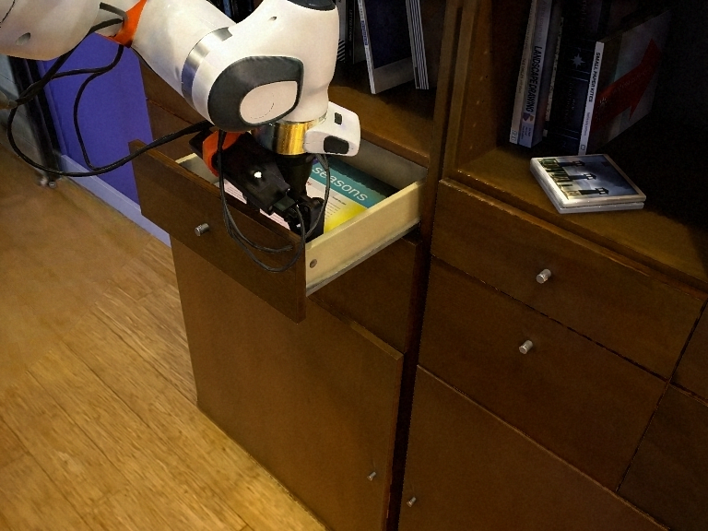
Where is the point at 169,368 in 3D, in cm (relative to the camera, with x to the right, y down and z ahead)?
(-56.8, 31.6, 205.4)

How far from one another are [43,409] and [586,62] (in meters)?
1.731

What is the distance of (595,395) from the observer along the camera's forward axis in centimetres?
86.2

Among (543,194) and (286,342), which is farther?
(286,342)

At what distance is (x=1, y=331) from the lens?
7.093ft

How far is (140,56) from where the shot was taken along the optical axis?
71.2 cm

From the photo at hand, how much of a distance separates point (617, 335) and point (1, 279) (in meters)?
2.211

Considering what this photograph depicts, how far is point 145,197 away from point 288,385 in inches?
23.82

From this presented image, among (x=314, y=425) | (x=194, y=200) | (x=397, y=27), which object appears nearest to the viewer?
(x=194, y=200)

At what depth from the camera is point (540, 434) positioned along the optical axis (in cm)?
96.7

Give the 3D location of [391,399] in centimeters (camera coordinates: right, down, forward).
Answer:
(6.6, 23.5, 117.4)

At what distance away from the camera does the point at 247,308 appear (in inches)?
55.93

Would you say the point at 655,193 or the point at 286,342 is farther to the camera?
the point at 286,342

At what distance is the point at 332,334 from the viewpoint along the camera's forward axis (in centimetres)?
122.0

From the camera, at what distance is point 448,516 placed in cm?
123.9

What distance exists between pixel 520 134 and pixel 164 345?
5.000ft

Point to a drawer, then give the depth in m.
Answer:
[565, 272], 0.807 m

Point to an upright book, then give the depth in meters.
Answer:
[523, 82], 0.888 meters

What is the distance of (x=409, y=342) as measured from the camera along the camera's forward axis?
1.107m
